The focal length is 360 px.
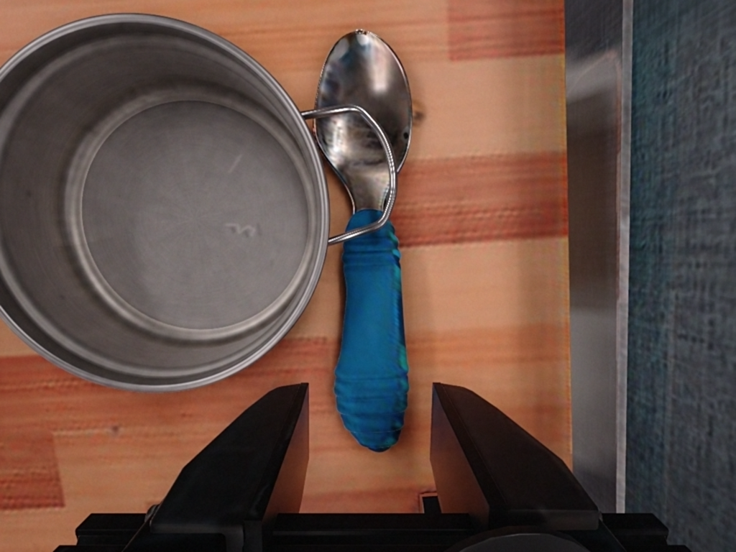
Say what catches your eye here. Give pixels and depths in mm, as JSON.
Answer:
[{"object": "spoon", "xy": [381, 384], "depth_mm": 118}, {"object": "silver metal container", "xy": [173, 180], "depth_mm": 123}]

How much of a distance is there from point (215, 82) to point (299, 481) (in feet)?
0.392

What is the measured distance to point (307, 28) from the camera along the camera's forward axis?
11.9 cm

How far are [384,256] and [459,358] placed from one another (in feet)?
0.164

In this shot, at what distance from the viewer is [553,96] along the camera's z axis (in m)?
0.122

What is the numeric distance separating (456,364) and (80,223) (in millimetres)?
142

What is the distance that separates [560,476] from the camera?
60 millimetres

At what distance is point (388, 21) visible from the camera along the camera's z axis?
4.67 inches

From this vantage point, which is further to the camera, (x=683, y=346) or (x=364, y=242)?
(x=683, y=346)

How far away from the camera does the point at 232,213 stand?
0.124 m

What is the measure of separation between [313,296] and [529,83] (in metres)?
0.104

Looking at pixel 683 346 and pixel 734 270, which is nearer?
pixel 734 270

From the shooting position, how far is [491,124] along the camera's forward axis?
0.123 meters

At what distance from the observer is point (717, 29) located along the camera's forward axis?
0.379 feet

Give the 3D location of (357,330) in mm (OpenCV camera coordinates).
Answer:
(-3, 17, 115)

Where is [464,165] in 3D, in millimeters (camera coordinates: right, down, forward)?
(34, -38, 124)

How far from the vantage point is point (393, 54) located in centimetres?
11.2
